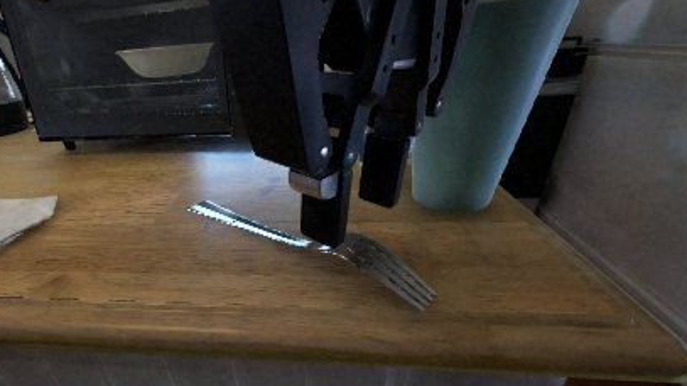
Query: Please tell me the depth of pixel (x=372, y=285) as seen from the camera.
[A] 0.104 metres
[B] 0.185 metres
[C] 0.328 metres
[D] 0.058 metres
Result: B
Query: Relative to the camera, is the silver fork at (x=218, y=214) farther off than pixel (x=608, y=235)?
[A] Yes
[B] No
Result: B
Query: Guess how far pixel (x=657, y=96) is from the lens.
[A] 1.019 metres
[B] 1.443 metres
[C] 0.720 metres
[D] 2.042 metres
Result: B
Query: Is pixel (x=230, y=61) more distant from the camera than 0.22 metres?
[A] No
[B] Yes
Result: A
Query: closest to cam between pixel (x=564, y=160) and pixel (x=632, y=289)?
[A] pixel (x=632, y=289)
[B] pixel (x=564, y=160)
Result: A
